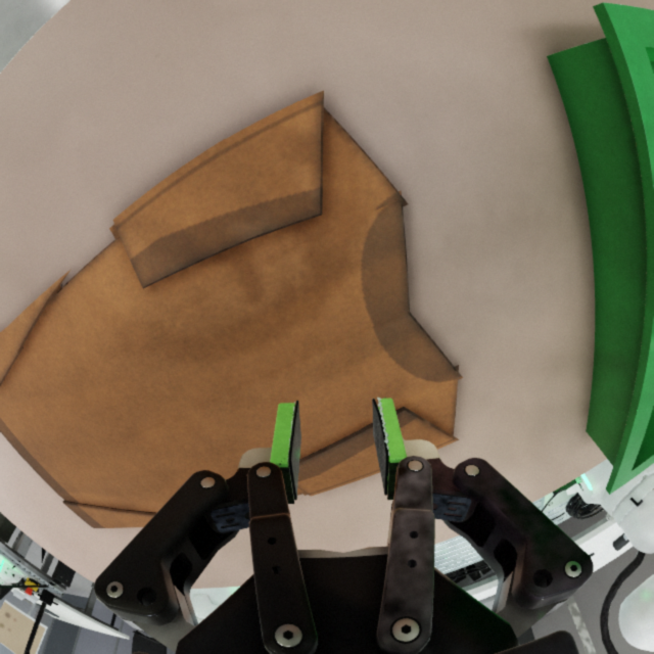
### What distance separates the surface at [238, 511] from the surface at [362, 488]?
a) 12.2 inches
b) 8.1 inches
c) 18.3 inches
b

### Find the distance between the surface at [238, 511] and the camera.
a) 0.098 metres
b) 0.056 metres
a

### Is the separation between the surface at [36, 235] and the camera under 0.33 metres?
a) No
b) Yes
b

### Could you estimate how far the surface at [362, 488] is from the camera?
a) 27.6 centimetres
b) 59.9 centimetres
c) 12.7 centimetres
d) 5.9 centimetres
a

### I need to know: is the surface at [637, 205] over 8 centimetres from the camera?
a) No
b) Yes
b

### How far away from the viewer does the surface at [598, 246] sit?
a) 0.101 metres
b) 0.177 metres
b

